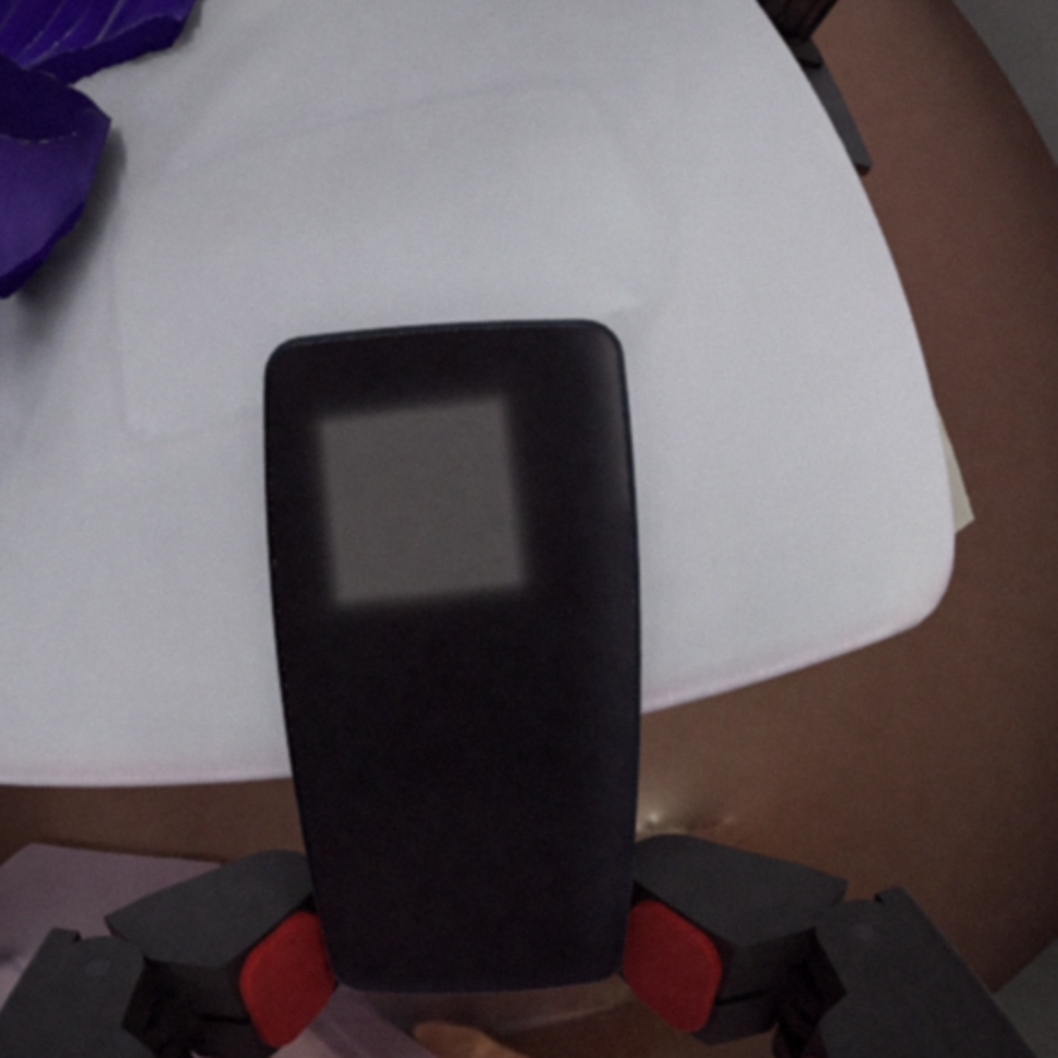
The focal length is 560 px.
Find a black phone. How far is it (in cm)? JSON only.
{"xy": [507, 646], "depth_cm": 10.3}
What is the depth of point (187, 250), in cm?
14.2
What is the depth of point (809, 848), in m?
0.924
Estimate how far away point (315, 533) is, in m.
0.103
